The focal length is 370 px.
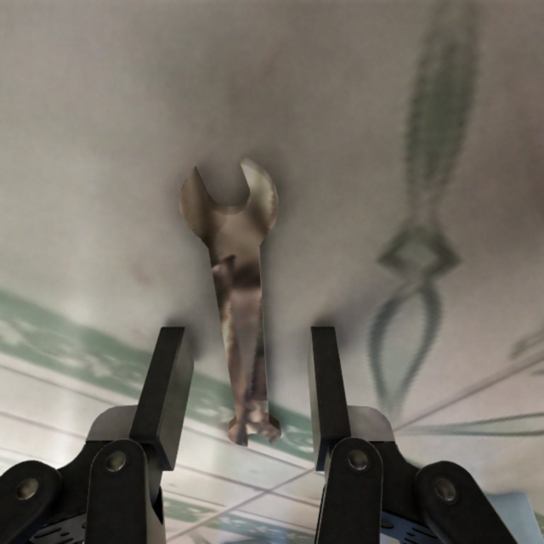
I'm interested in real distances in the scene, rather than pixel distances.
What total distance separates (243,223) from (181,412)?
65mm

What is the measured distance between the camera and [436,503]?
8.0 cm

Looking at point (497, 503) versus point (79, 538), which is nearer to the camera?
point (79, 538)

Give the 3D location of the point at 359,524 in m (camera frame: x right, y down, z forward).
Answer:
(0.018, 0.052, 0.077)

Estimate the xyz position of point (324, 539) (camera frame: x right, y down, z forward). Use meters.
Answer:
(0.011, 0.054, 0.075)

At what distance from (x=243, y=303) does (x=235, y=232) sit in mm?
26

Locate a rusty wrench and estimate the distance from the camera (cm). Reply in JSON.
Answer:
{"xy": [244, 233], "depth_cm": 9.5}

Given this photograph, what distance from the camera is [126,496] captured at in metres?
0.08

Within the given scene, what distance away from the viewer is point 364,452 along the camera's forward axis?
8.8cm

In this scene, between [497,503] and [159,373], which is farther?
[497,503]

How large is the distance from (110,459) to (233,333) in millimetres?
48

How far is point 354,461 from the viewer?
0.282 ft

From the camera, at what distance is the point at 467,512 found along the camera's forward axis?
3.09 inches

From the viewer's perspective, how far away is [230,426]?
16.2cm

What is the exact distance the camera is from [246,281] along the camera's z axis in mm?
105

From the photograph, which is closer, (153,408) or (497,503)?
(153,408)

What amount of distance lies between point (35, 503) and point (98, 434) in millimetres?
19

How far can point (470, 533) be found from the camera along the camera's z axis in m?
0.08
